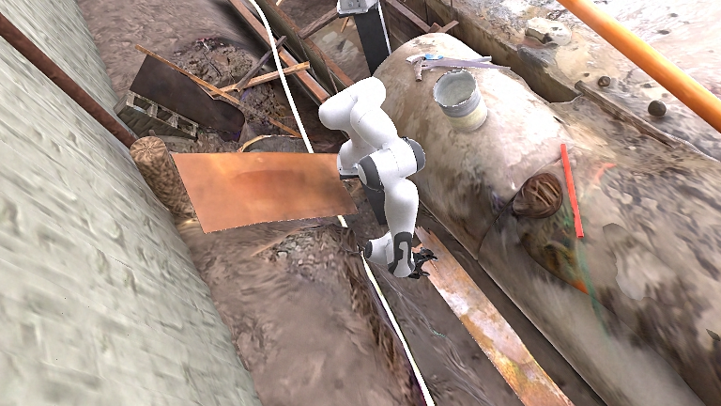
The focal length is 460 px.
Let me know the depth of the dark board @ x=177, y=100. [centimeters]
231 centimeters
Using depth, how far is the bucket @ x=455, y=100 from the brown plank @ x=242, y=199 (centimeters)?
101 centimeters
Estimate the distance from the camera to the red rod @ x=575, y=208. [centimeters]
161 centimeters
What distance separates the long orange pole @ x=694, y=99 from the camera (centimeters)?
173 centimeters
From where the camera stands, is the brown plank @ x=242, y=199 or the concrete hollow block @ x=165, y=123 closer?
the brown plank
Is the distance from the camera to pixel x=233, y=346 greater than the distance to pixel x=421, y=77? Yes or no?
no
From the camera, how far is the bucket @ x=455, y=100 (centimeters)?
201 centimeters
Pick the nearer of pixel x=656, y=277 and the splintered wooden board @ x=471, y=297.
pixel x=656, y=277
